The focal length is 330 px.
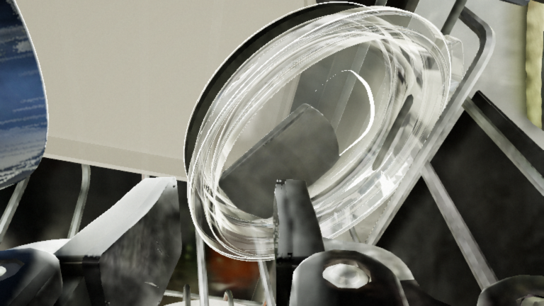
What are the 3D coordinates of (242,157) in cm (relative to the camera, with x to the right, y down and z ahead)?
(-0.8, 0.1, 9.6)

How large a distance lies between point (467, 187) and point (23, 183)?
15.7 cm

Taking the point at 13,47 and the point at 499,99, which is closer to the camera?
the point at 13,47

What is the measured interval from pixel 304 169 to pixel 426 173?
0.043 metres

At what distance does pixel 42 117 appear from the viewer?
0.077 metres

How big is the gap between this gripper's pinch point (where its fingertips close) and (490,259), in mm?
70

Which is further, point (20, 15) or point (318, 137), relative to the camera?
point (318, 137)

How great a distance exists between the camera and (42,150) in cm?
8.4

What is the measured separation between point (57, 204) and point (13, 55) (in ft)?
0.619

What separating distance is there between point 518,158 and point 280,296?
7.5cm

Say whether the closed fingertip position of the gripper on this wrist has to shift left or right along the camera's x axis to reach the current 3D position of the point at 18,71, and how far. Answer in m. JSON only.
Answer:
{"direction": "left", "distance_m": 0.040}

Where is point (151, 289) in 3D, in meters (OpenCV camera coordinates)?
(-0.023, 0.026, 0.063)

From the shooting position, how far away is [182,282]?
10.79 inches

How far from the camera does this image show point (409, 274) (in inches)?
1.86

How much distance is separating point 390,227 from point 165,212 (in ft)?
0.342

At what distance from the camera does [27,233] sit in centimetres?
24.0

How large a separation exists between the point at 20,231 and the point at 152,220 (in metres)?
0.240

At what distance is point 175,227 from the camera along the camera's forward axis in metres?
0.081

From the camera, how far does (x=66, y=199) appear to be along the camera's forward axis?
0.219m

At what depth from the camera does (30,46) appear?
0.068 meters

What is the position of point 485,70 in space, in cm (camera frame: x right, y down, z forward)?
(11.3, -4.4, 17.6)

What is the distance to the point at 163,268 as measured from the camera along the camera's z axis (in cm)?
7.0

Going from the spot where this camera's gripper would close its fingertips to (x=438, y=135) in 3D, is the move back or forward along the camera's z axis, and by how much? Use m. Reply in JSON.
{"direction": "forward", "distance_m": 0.025}

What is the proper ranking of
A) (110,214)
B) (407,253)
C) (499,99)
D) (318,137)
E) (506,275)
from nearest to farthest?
1. (110,214)
2. (506,275)
3. (318,137)
4. (407,253)
5. (499,99)

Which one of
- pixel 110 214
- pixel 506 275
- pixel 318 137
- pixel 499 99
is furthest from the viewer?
pixel 499 99

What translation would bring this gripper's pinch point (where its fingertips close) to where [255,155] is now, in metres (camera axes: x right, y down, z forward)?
(0.007, -0.015, 0.013)

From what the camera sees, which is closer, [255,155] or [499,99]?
[255,155]
